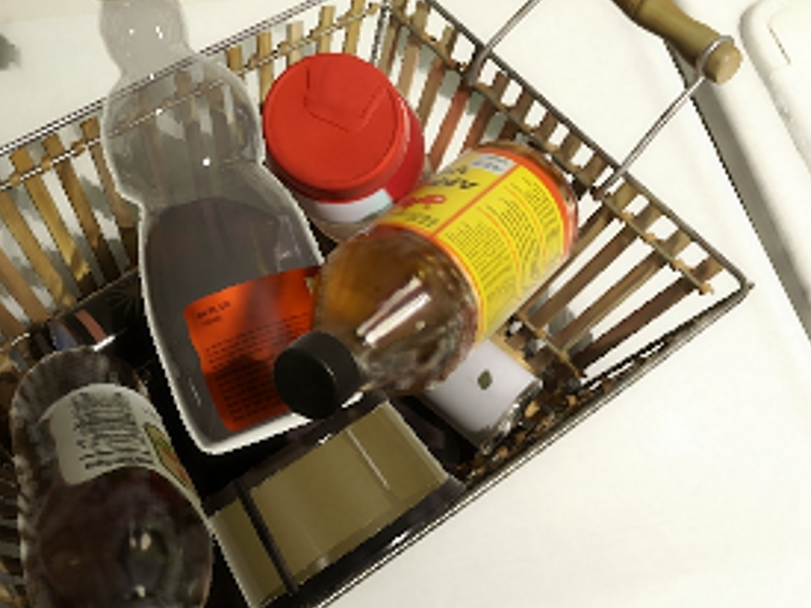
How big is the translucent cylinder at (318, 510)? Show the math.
True size ≈ 8.3 cm
Endpoints: (230, 568), (421, 444)
Size in the image = √((421 - 230)² + (568 - 444)²) = 228 px
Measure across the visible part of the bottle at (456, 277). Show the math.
True size ≈ 6.8 cm
Endpoints: (398, 200), (497, 330)
Size in the image = √((497 - 398)² + (330 - 200)²) = 163 px
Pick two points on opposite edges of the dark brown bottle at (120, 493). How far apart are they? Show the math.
True size ≈ 6.3 cm
Endpoints: (18, 525), (185, 473)
Size in the image = √((185 - 18)² + (525 - 473)²) = 175 px
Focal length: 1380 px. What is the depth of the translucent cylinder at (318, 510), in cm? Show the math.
Depth = focal length × true size / size in the image = 1380 × 8.3 / 228 = 50.2 cm
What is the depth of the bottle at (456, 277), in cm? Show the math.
Depth = focal length × true size / size in the image = 1380 × 6.8 / 163 = 57.6 cm
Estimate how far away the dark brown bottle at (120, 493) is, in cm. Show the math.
Depth = focal length × true size / size in the image = 1380 × 6.3 / 175 = 49.7 cm
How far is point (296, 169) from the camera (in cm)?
58.2
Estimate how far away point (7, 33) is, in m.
0.79
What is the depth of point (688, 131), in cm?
78.0
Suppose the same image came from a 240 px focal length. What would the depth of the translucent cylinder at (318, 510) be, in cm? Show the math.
Depth = focal length × true size / size in the image = 240 × 8.3 / 228 = 8.7 cm
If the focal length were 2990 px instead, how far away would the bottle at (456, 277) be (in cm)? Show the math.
Depth = focal length × true size / size in the image = 2990 × 6.8 / 163 = 124.7 cm
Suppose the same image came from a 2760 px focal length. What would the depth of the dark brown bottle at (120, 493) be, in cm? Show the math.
Depth = focal length × true size / size in the image = 2760 × 6.3 / 175 = 99.4 cm
